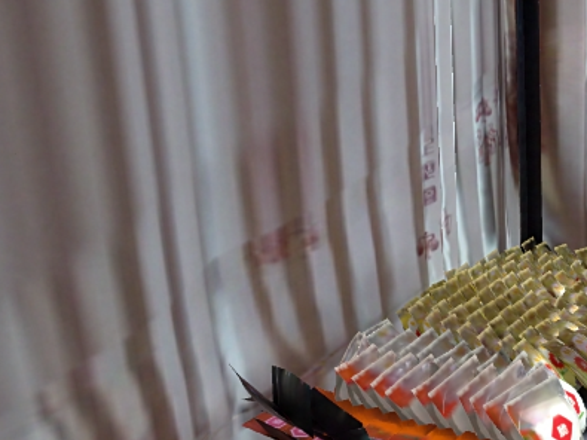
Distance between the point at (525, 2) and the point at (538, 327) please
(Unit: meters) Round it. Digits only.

0.5

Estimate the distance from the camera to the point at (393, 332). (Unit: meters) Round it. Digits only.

1.3

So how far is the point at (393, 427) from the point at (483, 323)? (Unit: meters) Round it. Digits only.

0.2

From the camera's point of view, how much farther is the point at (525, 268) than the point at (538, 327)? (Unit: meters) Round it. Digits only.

0.2

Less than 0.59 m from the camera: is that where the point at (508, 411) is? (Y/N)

N.

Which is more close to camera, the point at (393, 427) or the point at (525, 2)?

point at (393, 427)

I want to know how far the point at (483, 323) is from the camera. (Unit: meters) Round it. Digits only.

1.2

